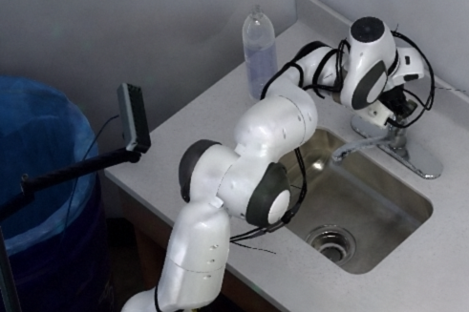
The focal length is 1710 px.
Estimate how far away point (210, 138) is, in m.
3.857
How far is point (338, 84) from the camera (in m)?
3.351
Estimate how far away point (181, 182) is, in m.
3.104
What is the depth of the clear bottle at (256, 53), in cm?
386.1
